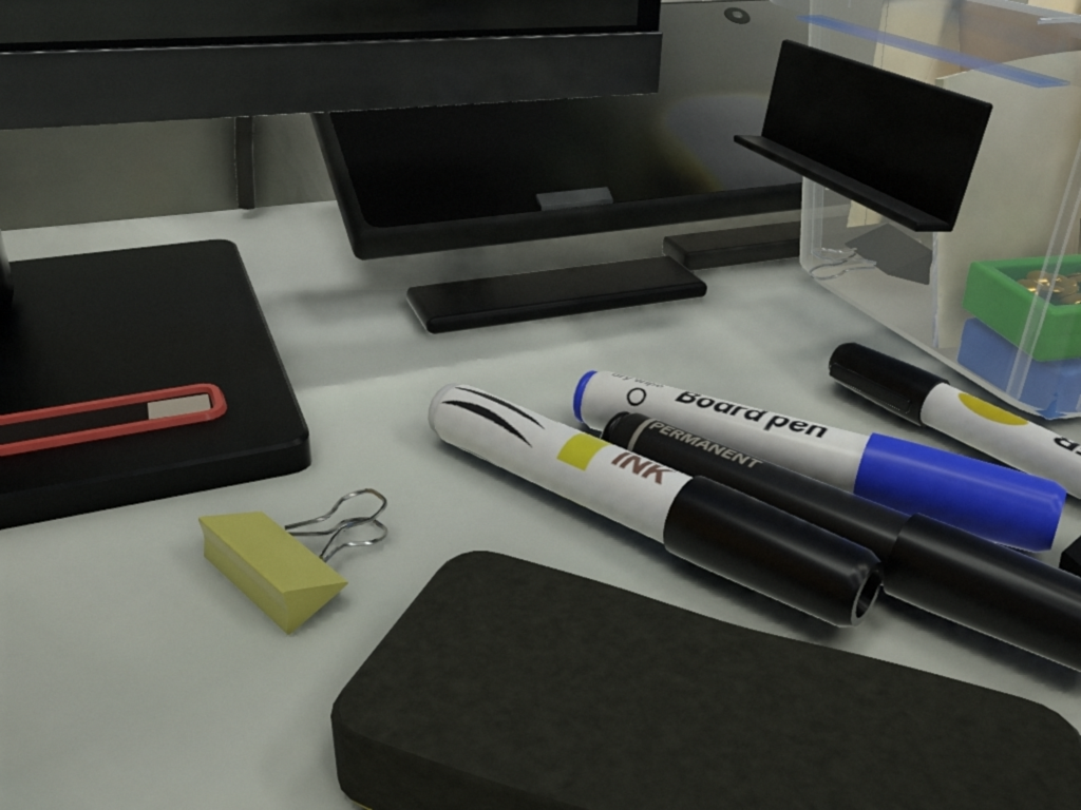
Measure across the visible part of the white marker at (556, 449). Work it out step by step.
Real span: about 1.8 cm
Endpoints: (540, 486), (567, 426)
Span in pixels = sqrt((567 - 540)^2 + (486 - 426)^2) = 66 px
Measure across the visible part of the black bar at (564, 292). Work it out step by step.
Real span: about 11.3 cm
Endpoints: (414, 311), (696, 276)
Span in pixels = sqrt((696 - 414)^2 + (311 - 276)^2) = 284 px
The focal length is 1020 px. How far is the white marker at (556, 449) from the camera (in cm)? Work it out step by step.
Distance from the camera = focal length * real span / span in pixels = 1020 * 1.8 / 66 = 27.8 cm
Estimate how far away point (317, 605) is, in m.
0.234
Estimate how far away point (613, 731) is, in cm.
18.3
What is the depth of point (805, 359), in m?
0.358
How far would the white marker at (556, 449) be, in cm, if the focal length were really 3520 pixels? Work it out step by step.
Distance from the camera = focal length * real span / span in pixels = 3520 * 1.8 / 66 = 96.0 cm
